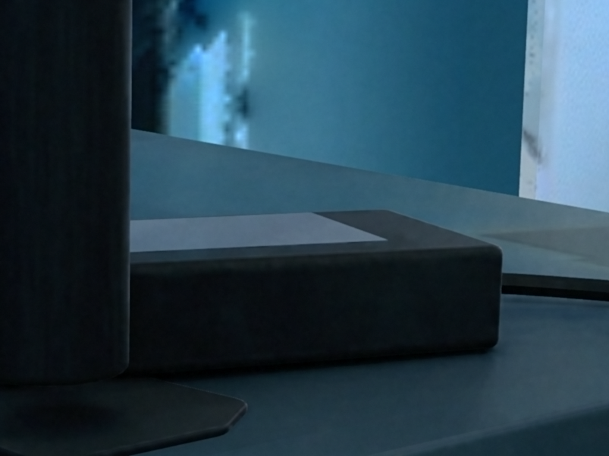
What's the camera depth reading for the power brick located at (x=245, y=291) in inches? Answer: 21.2 in
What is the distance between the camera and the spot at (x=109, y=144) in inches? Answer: 18.1 in
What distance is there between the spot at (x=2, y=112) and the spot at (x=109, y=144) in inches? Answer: 1.1 in
